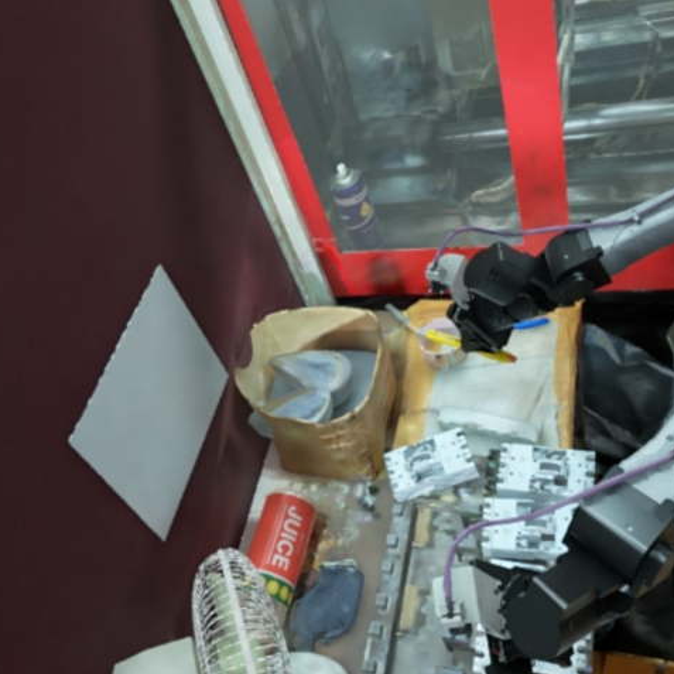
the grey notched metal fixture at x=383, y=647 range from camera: 1046 mm
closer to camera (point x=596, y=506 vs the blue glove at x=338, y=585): point x=596, y=506
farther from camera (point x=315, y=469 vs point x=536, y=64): point x=315, y=469
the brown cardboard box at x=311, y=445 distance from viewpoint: 1230 mm
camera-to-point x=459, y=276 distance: 1088 mm
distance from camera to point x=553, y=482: 1103 mm
